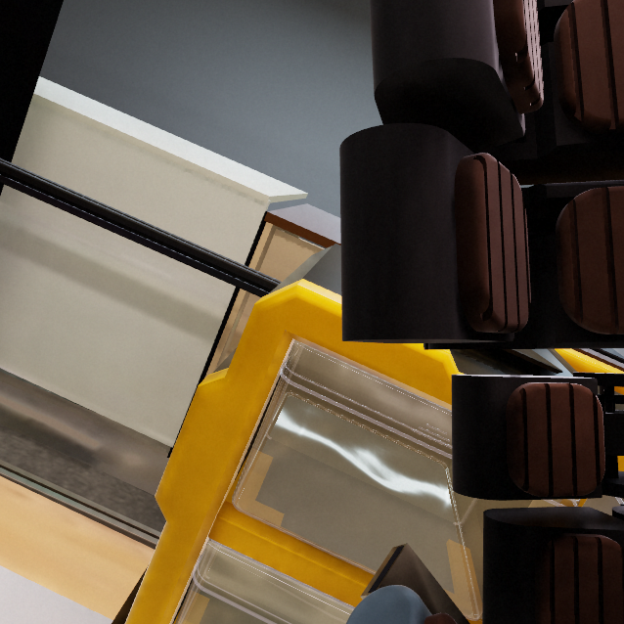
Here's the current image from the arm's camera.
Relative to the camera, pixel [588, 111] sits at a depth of 6.2cm.
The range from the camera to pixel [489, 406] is 8.6cm.
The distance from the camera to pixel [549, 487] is 8.5cm.
